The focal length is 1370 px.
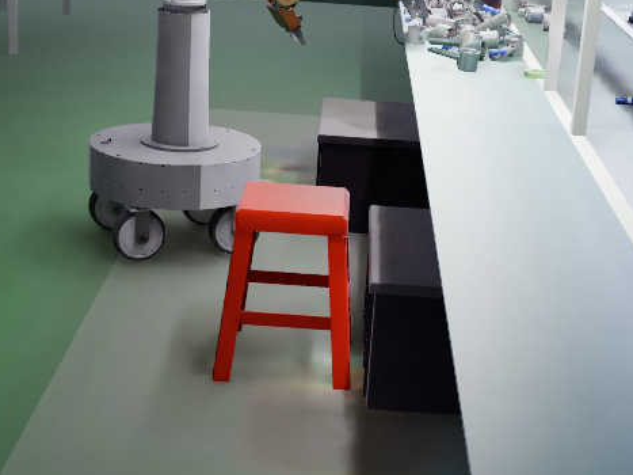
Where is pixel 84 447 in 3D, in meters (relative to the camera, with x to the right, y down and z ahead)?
(-0.516, 0.467, 3.056)

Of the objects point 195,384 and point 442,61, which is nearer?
point 195,384

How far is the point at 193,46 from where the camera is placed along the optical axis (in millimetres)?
4191

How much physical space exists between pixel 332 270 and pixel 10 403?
83.4cm

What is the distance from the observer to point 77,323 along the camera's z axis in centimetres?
374.3

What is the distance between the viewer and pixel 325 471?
9.888 feet

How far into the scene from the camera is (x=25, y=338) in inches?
142.59

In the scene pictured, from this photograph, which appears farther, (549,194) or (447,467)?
(447,467)

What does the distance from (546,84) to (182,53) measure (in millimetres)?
1281

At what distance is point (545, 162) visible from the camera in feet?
8.899

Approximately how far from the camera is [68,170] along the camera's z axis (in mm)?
5189

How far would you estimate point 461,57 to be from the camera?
3.559m

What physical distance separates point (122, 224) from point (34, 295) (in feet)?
1.283

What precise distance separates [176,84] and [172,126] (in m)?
0.133

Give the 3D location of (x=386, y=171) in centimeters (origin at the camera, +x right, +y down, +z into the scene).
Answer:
(23.7, -22.1, 459.5)

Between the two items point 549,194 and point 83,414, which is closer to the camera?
point 549,194

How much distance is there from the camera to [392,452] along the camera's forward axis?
3.120 meters
